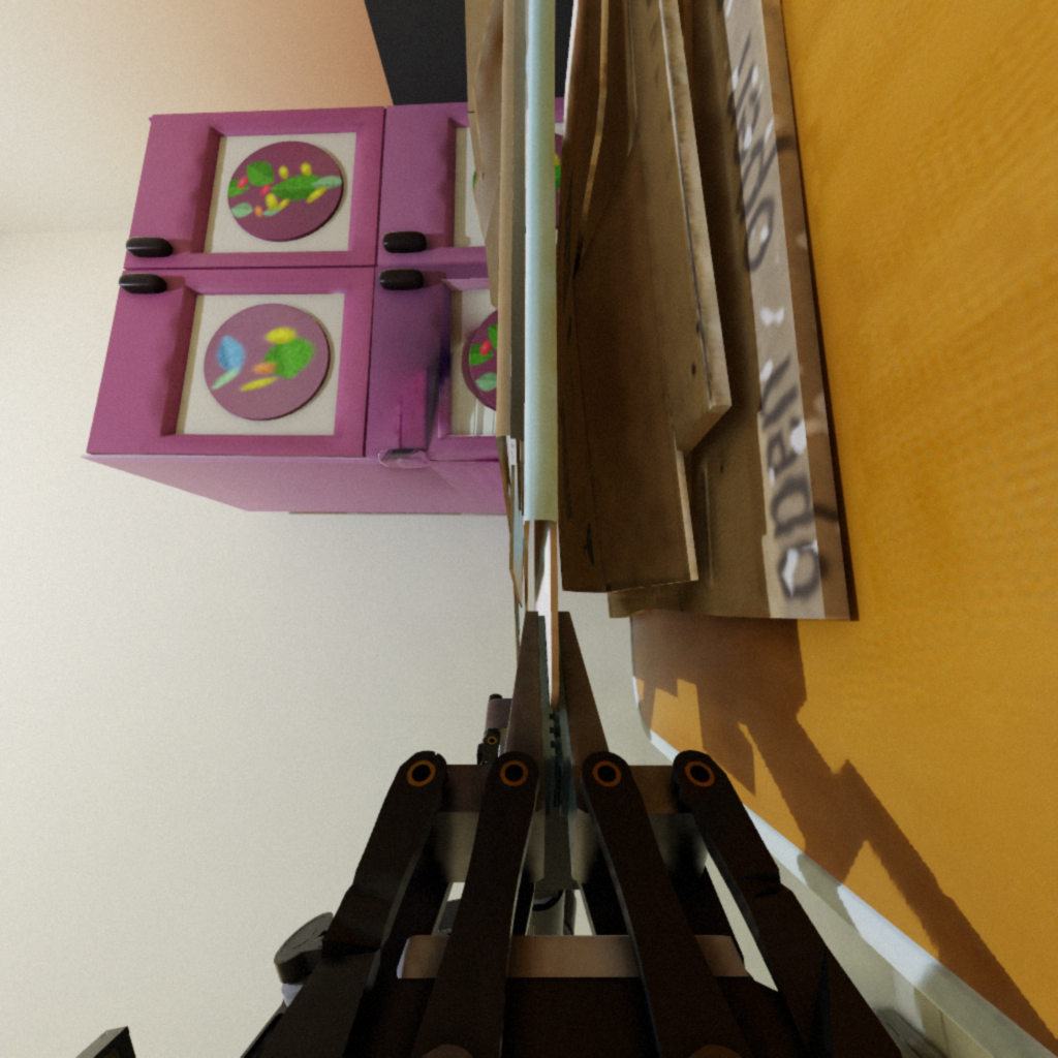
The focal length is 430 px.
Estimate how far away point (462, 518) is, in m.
1.302
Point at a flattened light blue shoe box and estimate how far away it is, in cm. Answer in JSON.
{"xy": [537, 282], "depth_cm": 13.1}
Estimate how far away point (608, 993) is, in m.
0.065
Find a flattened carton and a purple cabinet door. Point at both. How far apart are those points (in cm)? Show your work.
Flattened carton: pixel (629, 501), depth ≈ 20.0 cm
Purple cabinet door: pixel (187, 392), depth ≈ 83.9 cm
Difference across the image ≈ 76.4 cm
Depth difference = 83.9 − 20.0 = 63.9 cm
Distance = √(difference across the image² + depth difference²) = √(76.4² + 63.9²) = 99.6 cm
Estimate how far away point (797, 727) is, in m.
0.119
